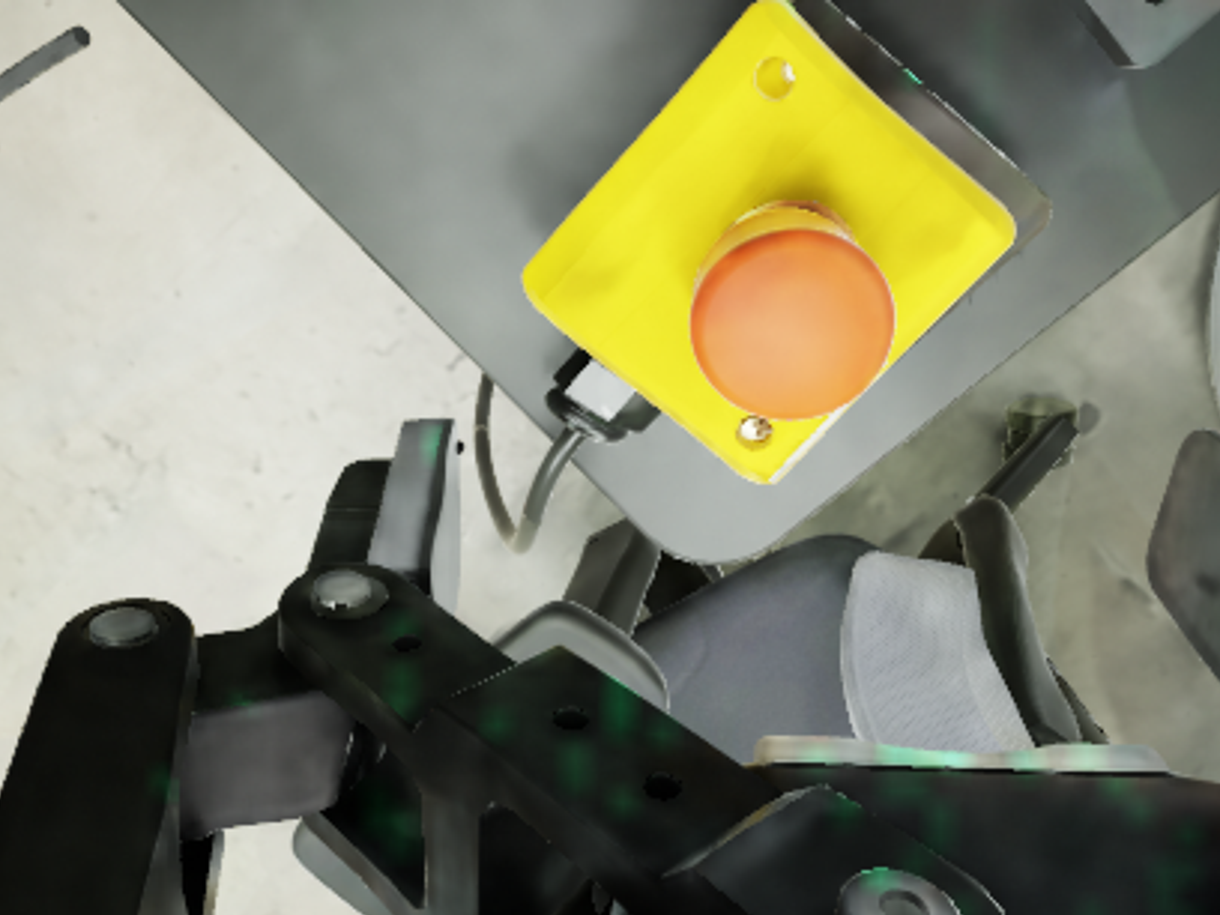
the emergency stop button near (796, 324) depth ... 23.2cm
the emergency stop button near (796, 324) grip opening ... 4.2cm
